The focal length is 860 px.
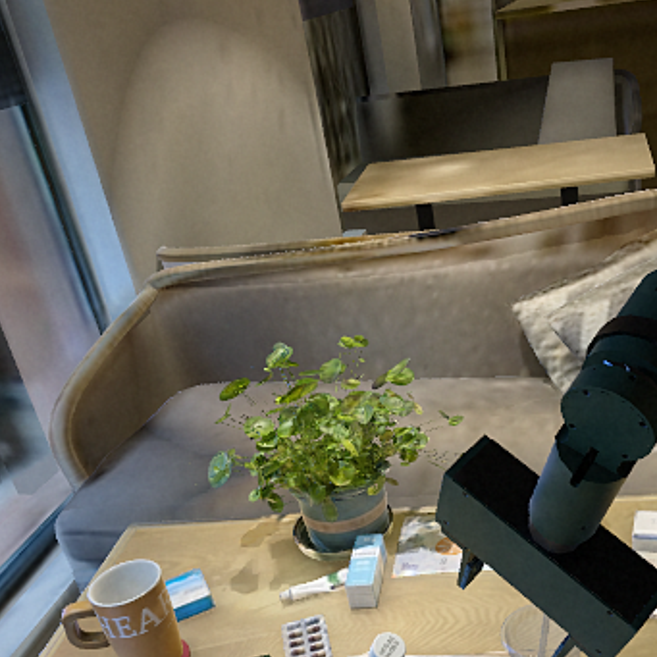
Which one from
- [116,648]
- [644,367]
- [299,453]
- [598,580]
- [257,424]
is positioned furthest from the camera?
[299,453]

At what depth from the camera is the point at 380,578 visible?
45.44 inches

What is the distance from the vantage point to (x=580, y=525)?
18.43 inches

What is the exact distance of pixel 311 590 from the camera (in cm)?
116.5

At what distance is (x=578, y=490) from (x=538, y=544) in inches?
3.46

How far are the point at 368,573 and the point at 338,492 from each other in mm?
149

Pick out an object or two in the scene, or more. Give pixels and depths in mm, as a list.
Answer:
- green potted plant [341, 488]: 1193 mm
- pill blister pack [303, 654]: 1062 mm
- brown cup [155, 638]: 1052 mm

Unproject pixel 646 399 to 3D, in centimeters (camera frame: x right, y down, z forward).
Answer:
(15.0, 3.3, 39.4)

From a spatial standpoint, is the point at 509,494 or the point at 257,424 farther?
the point at 257,424

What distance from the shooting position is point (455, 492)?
548mm

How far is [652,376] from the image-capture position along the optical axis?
0.407m

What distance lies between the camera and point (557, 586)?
0.518 m

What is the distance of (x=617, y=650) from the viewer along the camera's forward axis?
508 mm

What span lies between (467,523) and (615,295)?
1472 mm

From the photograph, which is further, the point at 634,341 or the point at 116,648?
the point at 116,648

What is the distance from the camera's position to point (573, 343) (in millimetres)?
1895

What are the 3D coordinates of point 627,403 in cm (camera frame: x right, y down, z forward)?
(14.0, 3.5, 39.2)

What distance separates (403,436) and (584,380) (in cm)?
78.6
